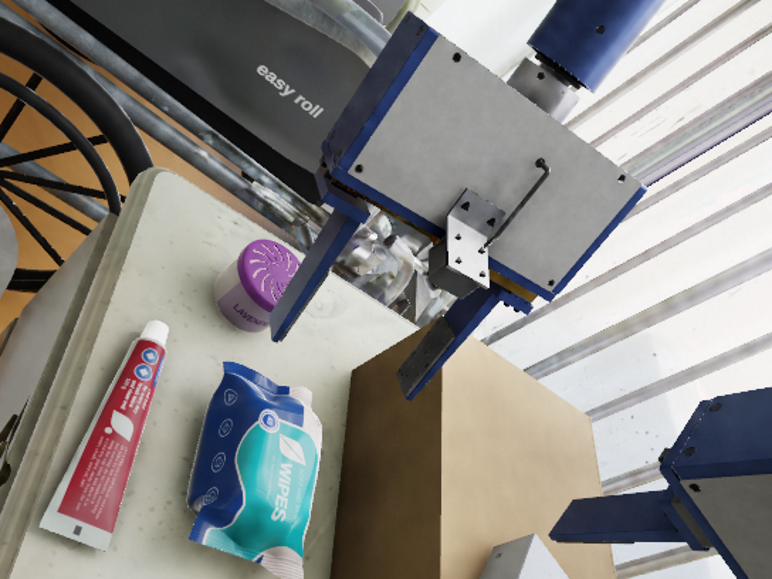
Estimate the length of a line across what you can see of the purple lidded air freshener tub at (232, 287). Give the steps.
Physical size ≈ 5.2 cm
Opposite edges: (221, 272), (257, 331)
Apparent size = √((257 - 221)² + (331 - 272)²) = 69 px
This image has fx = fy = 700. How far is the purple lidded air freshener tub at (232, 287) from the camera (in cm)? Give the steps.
Distance from the camera = focal length · physical size / apparent size = 700 · 5.2 / 69 = 52.8 cm
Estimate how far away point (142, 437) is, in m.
0.438
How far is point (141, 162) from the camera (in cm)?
75.3
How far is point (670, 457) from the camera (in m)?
0.268
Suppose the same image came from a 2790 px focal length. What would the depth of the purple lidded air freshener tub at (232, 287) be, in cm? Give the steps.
Distance from the camera = focal length · physical size / apparent size = 2790 · 5.2 / 69 = 210.3 cm
